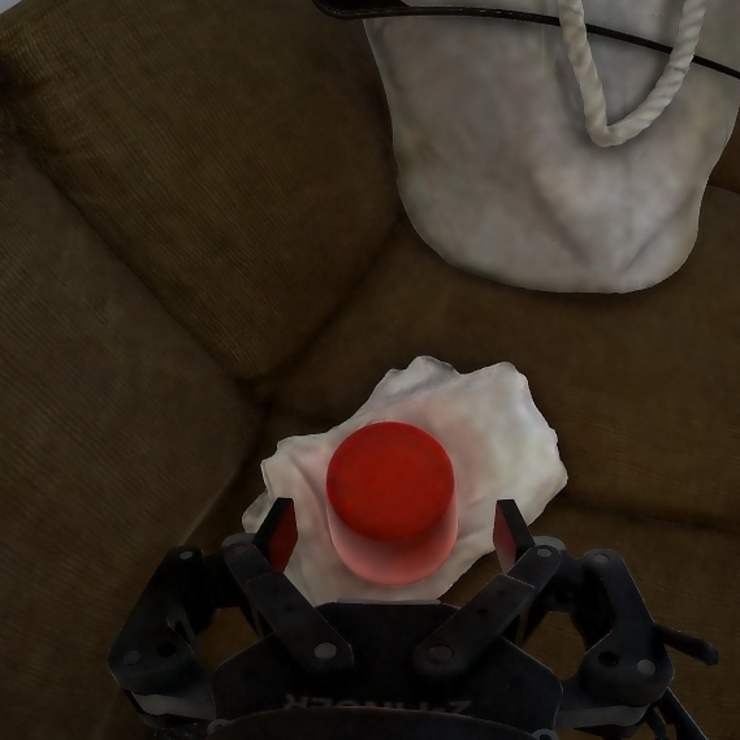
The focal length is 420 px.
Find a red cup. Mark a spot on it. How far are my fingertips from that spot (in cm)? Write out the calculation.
Where the fingertips would meet: at (395, 506), depth ≈ 18.3 cm
Red cup: at (412, 510), depth ≈ 16.5 cm
Forward = object depth - fingertip depth = 16.5 - 18.3 = -1.8 cm
Right of the fingertips ≈ 0.8 cm
Down from the fingertips ≈ -0.3 cm
Straight-line distance = √(forward² + right² + down²) = √((-1.8)² + 0.8² + (-0.3)²) = 2.0 cm
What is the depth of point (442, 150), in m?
0.296
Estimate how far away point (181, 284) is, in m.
0.262
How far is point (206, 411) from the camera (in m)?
0.270
